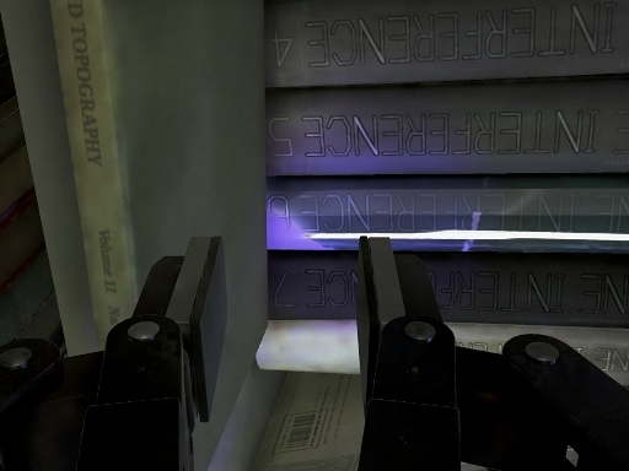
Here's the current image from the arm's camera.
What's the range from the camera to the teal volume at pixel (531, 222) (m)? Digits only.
0.327

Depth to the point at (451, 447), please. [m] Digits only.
0.086

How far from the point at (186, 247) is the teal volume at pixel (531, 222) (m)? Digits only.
0.171

